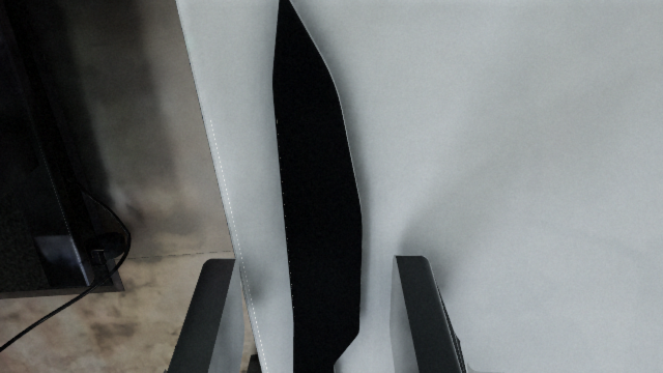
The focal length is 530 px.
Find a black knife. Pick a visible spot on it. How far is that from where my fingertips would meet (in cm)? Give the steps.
Where the fingertips would meet: pixel (320, 295), depth ≈ 10.7 cm
Black knife: pixel (314, 110), depth ≈ 8.9 cm
Forward = object depth - fingertip depth = 8.9 - 10.7 = -1.8 cm
Right of the fingertips ≈ -0.1 cm
Down from the fingertips ≈ -3.4 cm
Distance = √(forward² + right² + down²) = √((-1.8)² + (-0.1)² + (-3.4)²) = 3.8 cm
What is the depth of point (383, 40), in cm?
8.7
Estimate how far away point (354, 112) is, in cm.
9.3
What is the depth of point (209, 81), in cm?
9.1
